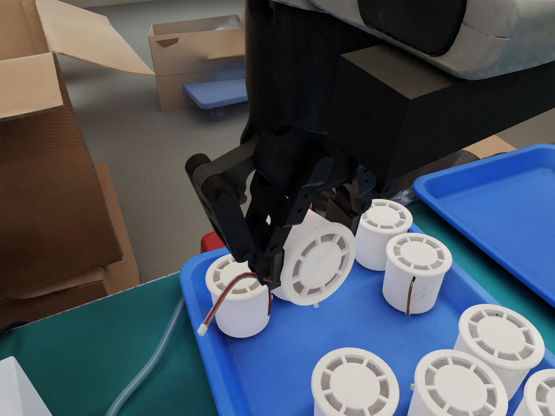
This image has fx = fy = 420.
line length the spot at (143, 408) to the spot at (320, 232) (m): 0.206
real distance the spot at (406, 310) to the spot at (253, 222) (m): 0.221
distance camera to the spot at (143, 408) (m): 0.325
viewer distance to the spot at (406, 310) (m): 0.386
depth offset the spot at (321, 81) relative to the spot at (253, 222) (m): -0.082
